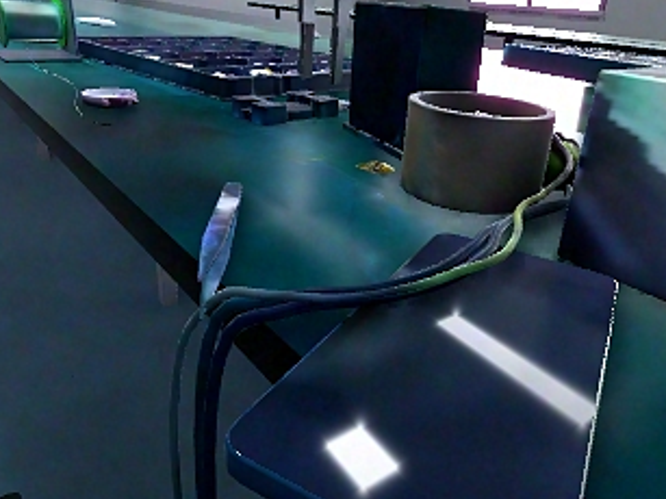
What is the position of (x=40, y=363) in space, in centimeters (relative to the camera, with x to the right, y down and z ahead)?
(-68.6, 26.3, 132.3)

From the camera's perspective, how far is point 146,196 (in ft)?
0.942

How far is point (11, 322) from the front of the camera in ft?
4.813

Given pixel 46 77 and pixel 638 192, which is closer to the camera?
pixel 638 192

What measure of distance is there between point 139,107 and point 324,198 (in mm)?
271

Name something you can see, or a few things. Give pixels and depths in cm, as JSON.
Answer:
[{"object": "dark flat slab", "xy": [406, 415], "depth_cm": 13.6}, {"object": "hollow open cylinder", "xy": [474, 148], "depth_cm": 27.1}, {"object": "dark rectangular box", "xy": [393, 72], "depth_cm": 36.1}, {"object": "dark grey holder jig", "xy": [300, 100], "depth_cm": 49.8}]

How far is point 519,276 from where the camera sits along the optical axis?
204 mm

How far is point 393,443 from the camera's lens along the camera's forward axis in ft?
0.418

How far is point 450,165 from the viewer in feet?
0.918

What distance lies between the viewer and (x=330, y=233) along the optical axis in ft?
0.837

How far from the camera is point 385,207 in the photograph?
289mm

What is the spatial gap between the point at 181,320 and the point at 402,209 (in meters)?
1.311

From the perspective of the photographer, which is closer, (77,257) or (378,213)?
(378,213)

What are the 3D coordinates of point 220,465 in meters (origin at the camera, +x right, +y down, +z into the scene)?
(-0.212, 0.412, 1.070)

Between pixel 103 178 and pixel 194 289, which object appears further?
pixel 103 178

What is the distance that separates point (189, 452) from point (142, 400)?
198 mm

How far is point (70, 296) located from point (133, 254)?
0.281 m

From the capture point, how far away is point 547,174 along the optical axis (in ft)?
1.069
